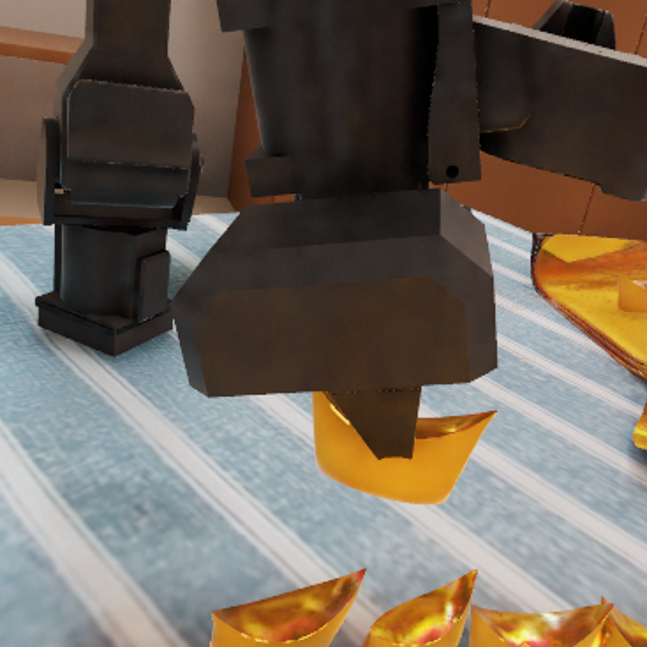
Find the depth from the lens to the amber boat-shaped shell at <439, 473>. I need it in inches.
9.9

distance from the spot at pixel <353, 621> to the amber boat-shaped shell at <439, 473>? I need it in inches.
3.8

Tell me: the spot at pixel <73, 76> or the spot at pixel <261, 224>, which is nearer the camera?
spot at pixel <261, 224>

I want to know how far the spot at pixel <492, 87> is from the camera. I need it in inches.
7.2

